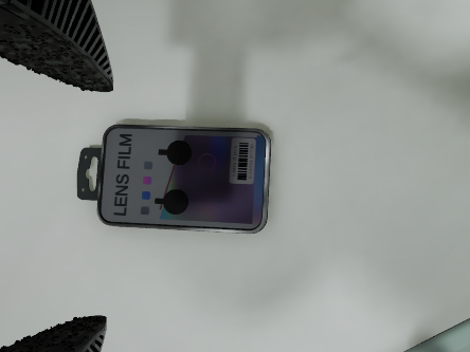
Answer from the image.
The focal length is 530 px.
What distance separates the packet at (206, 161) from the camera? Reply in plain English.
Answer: It's roughly 27.8 cm from the lens.
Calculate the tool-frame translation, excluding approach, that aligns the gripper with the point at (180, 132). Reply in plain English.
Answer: To center the point at (180, 132) on the tool axis, the gripper moves 0.2 cm to the left and 3.6 cm up.
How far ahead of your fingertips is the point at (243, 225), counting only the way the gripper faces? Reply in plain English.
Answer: About 7.9 cm along the axis.
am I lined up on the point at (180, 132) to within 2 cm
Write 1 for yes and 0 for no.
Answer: 0
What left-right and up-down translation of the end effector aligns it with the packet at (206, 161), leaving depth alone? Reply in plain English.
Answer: Adjust 1.3 cm to the right and 2.1 cm up.
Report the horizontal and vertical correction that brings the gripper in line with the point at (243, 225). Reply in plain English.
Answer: About 3.3 cm to the right and 1.3 cm down.
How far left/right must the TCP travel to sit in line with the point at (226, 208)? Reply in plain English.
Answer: 2.3 cm to the right, more or less.
